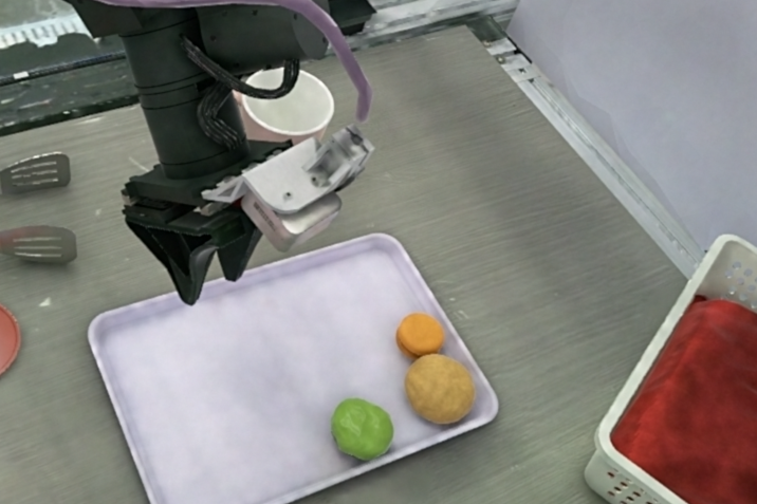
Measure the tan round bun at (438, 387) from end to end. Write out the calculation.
Actual size ~ 6.0 cm
Opposite edges: (407, 372), (472, 405)
Size in pixels = sqrt((472 - 407)**2 + (405 - 372)**2) = 73 px
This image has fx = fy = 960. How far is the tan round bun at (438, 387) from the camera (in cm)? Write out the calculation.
Depth = focal length * actual size / size in pixels = 960 * 6.0 / 73 = 78.9 cm
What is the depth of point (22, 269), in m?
0.837
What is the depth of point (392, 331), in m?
0.854
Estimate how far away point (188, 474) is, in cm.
74.0
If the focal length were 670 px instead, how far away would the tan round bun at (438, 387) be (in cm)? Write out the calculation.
Depth = focal length * actual size / size in pixels = 670 * 6.0 / 73 = 55.1 cm
